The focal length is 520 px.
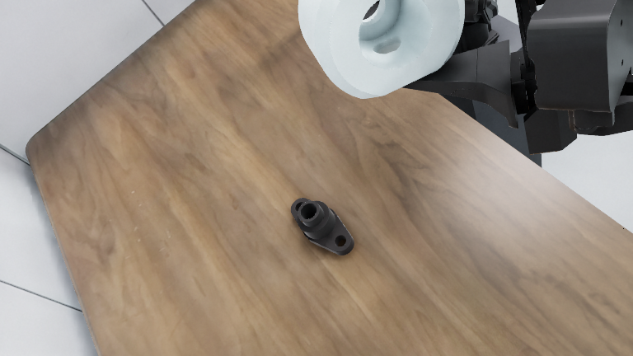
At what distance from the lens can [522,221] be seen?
0.583 m

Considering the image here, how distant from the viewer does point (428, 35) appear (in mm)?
312

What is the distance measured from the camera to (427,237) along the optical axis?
2.023 ft

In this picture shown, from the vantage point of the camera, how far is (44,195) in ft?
3.045

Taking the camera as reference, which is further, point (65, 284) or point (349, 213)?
point (65, 284)

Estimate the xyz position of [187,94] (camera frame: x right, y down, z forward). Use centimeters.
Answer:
(-22.9, -14.8, 91.5)

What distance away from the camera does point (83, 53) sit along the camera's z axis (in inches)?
39.48

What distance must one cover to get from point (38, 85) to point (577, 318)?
0.979 metres

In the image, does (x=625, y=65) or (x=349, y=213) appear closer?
(x=625, y=65)

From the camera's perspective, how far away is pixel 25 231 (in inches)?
34.61

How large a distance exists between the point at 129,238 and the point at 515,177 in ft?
1.853

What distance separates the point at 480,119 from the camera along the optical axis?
2.885 feet

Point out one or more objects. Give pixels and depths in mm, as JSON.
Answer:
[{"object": "black holder", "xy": [315, 223], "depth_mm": 636}]

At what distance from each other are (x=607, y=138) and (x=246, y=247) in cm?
110.5

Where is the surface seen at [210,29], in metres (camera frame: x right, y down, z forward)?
(-0.202, -0.283, 0.984)

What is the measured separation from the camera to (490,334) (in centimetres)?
53.9

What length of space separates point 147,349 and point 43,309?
199 millimetres

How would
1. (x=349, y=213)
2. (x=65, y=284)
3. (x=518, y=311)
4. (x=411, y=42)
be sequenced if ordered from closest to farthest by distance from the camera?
(x=411, y=42) → (x=518, y=311) → (x=349, y=213) → (x=65, y=284)
